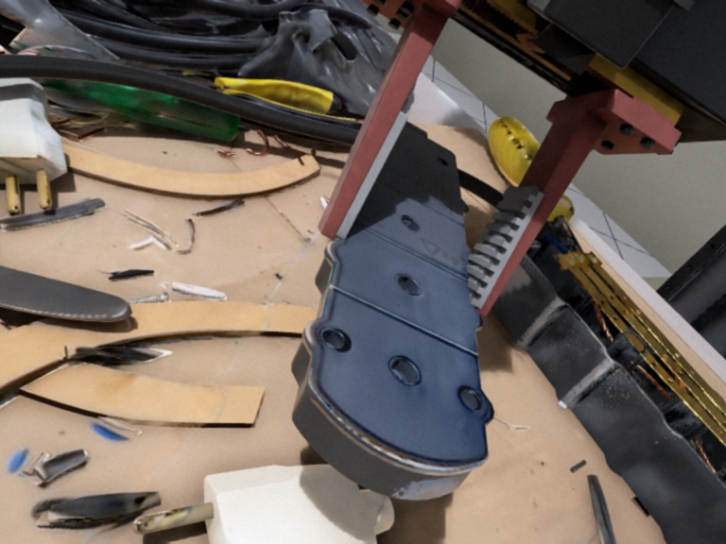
[request] For this image, determine the depth of the knife blade at (29,293). In metres, please. Just the number.
[reply] 0.168
[request] For this image, determine the depth of the curved tan strip at (136,404). In metres, please. Just the number.
[reply] 0.166
[request] The dark grey housing cover at (400,320) is how far from the camera? In metres, please. Just the number.
[reply] 0.145
[request] Let me know the depth of point (86,297). In metres, please. Just the number.
[reply] 0.173
[request] What is the Euclidean distance between the curved tan strip at (136,404) and the knife blade at (29,293)? In metres, please. Just the number.
[reply] 0.047
[request] Point (115,526) closer than point (430,501)? (yes/no)
[reply] yes
[request] how far is the dark grey housing cover at (400,320) from point (57,298) in real life
In metres, please. Just the number.
[reply] 0.106
[request] depth check: point (79,41) beyond point (57,298)? (yes/no)
[reply] yes
